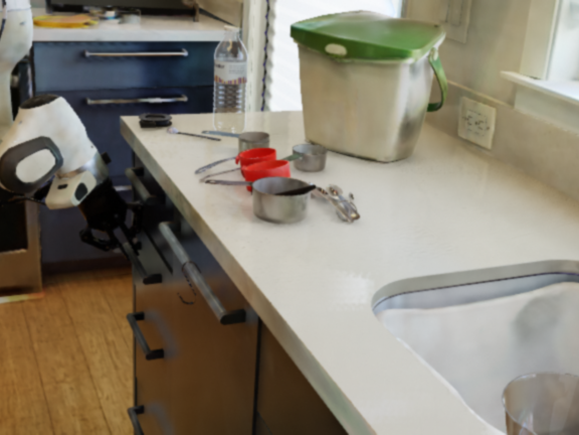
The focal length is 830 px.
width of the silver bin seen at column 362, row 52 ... 0.27 metres
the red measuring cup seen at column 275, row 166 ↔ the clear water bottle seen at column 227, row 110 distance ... 0.30 metres
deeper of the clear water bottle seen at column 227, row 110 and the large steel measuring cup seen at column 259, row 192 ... the clear water bottle
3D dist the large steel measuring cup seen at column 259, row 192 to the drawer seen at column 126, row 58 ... 1.72 metres
